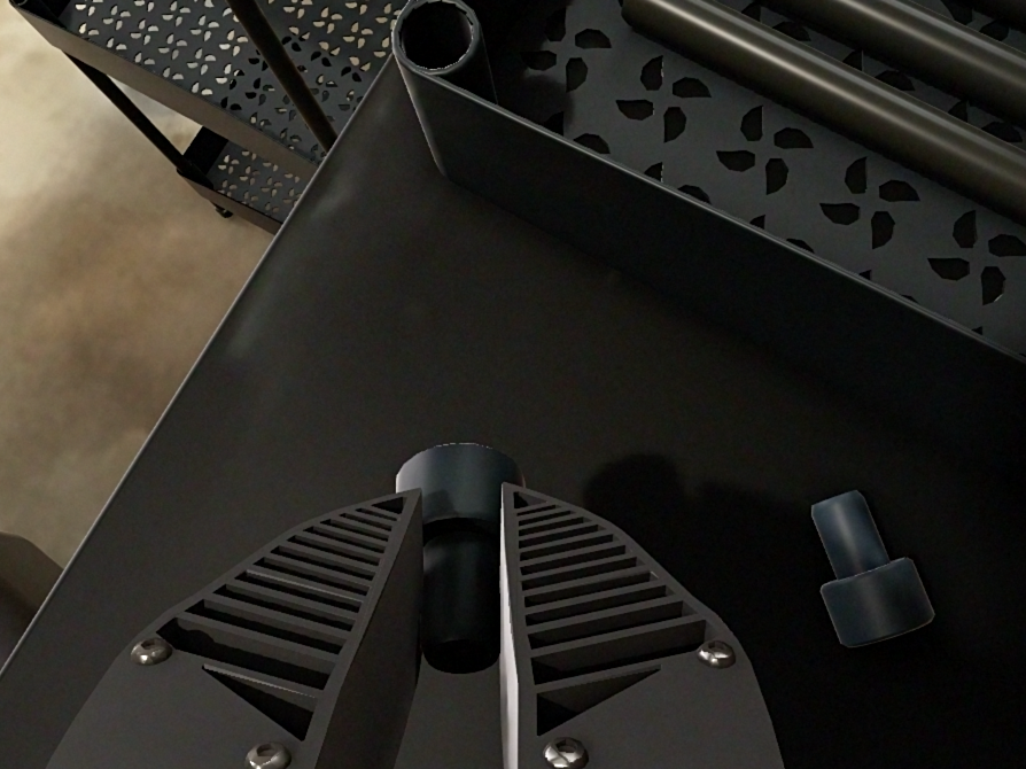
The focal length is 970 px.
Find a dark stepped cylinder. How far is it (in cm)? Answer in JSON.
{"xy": [845, 521], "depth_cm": 20.7}
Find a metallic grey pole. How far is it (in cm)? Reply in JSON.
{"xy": [763, 47], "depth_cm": 22.7}
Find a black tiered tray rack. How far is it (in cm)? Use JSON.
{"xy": [270, 44], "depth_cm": 51.6}
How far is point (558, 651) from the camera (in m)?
0.096
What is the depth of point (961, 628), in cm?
21.6
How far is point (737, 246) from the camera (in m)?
0.192
